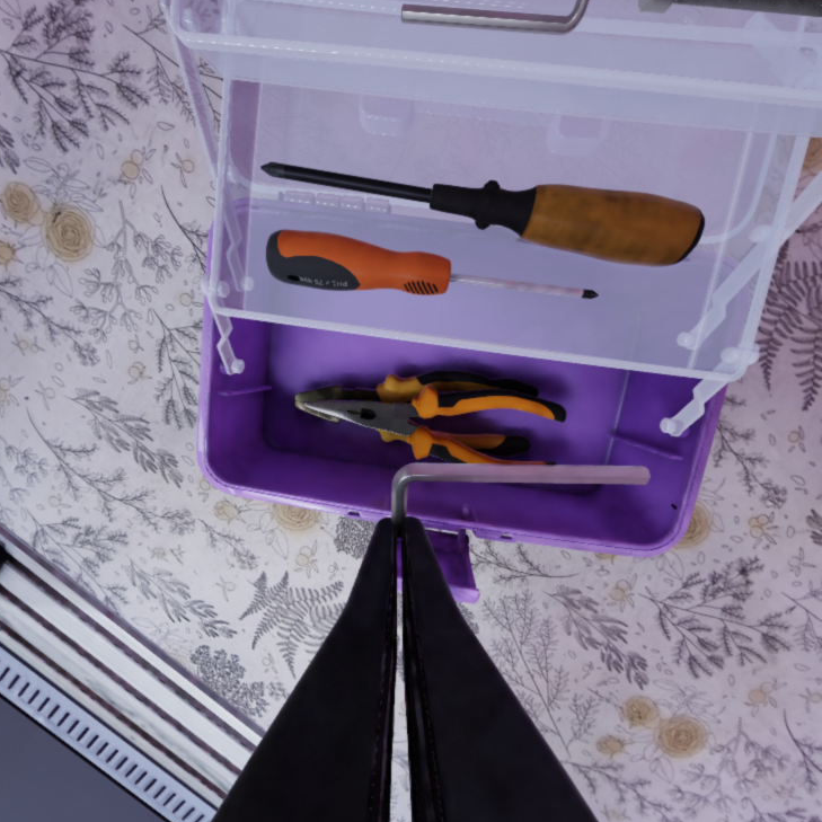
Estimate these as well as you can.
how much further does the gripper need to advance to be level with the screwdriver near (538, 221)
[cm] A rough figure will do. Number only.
10

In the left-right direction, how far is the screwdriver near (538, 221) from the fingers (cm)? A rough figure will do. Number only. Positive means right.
6

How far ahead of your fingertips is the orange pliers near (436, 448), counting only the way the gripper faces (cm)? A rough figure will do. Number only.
10

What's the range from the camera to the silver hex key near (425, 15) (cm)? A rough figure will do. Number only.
12

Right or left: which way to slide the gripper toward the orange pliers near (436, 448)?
right

